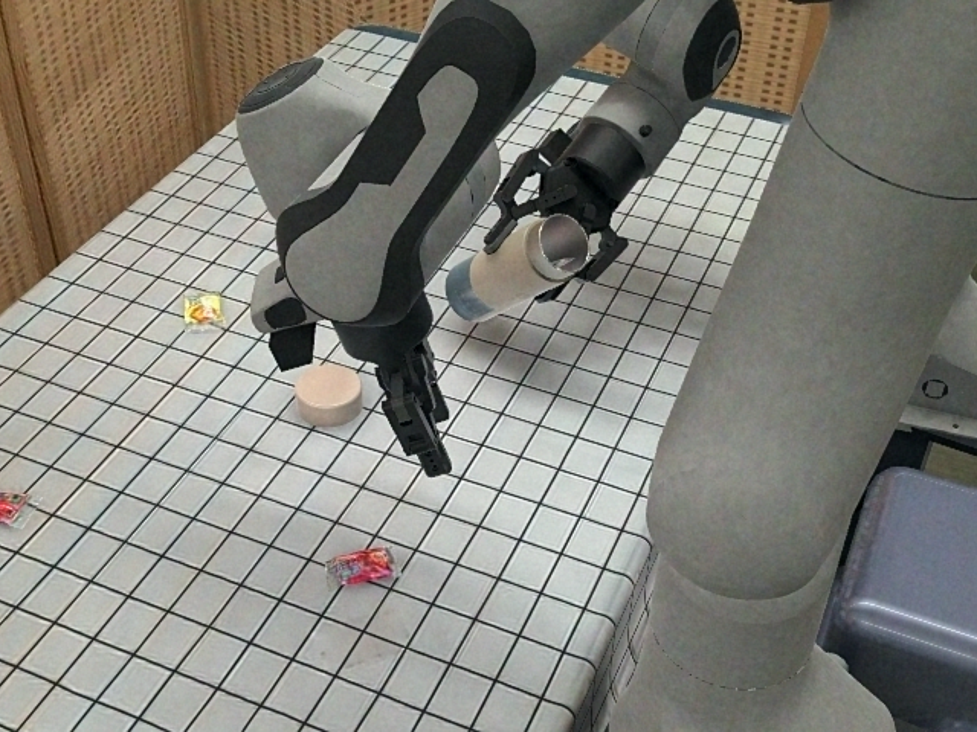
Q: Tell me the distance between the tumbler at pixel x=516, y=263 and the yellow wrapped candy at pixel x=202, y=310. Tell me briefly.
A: About 35.6 cm apart.
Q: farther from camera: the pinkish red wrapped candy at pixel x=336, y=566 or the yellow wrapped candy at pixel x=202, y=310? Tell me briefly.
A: The yellow wrapped candy, I'd say.
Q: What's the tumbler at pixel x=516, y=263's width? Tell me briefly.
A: About 5.9 cm, judging by the image.
